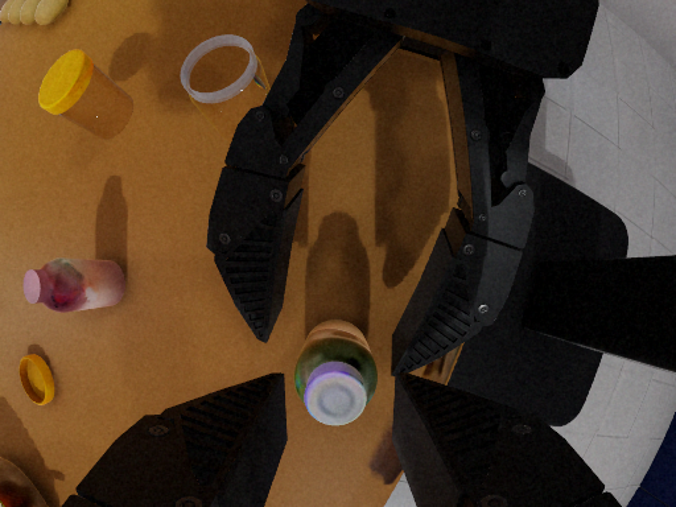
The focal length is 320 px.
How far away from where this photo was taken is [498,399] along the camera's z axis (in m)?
0.590

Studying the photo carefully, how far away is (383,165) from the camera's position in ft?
0.623

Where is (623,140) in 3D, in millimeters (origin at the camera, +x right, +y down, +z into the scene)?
(1267, -500, 953)

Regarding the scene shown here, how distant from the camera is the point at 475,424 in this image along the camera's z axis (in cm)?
6.4

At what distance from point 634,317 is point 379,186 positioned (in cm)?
41.9

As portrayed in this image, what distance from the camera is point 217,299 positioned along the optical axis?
0.186 meters

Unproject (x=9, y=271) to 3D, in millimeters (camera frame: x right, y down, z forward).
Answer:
(-306, 17, 185)

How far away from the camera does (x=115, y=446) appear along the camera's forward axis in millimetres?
46

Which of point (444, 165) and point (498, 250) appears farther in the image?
point (444, 165)

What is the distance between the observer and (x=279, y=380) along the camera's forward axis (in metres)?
0.096

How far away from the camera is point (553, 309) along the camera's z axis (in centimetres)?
50.0

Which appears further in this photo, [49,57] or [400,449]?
[49,57]

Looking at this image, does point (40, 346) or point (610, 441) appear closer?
point (40, 346)

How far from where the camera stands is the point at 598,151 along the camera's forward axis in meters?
0.948

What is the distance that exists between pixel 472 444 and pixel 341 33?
115mm

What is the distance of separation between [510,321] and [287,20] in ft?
2.141

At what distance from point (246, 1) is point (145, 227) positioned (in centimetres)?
19.5
